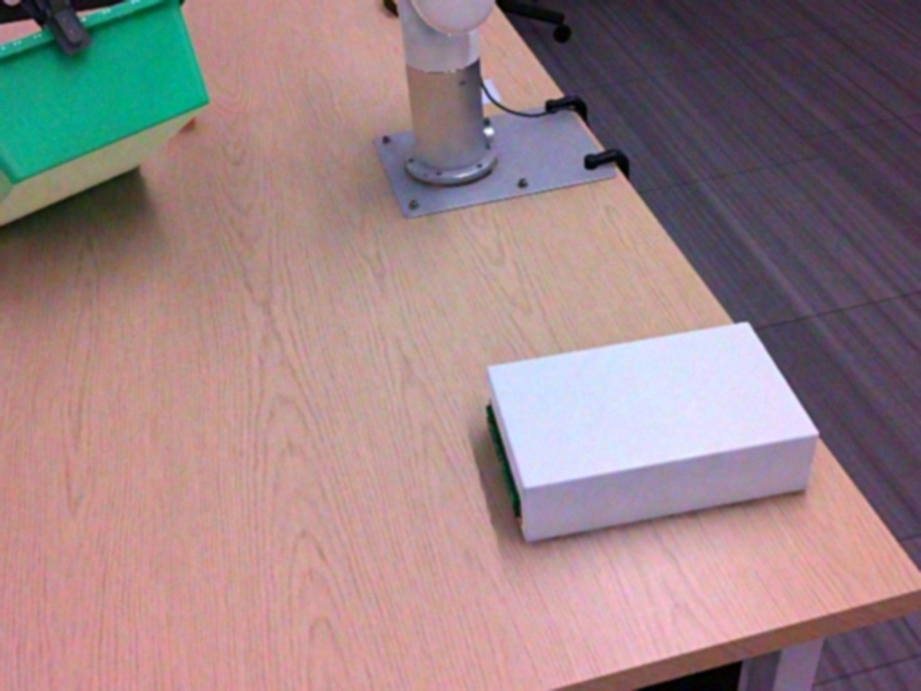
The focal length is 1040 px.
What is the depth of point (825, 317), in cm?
227.6
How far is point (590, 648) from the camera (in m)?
0.838
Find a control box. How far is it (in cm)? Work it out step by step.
Location: (609, 428)
Opposite edges: (497, 456), (797, 399)
Size in pixels = sqrt((797 - 497)^2 + (456 - 399)^2) = 305 px
True size: about 27.3 cm
Depth = focal length * true size / size in pixels = 1040 * 27.3 / 305 = 93.1 cm
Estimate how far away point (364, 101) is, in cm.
159.6
